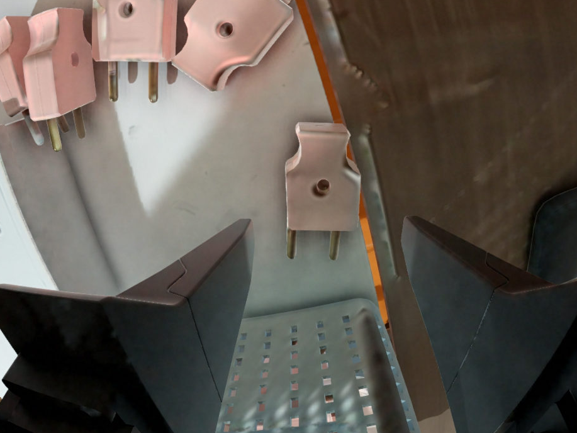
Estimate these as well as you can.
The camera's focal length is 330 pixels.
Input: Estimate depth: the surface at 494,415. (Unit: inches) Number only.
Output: 2
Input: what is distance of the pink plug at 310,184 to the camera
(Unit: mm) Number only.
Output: 128
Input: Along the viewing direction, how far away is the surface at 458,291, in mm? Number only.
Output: 70
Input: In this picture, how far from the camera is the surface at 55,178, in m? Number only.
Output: 0.13
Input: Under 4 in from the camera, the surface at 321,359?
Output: no
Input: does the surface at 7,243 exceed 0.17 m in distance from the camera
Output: no
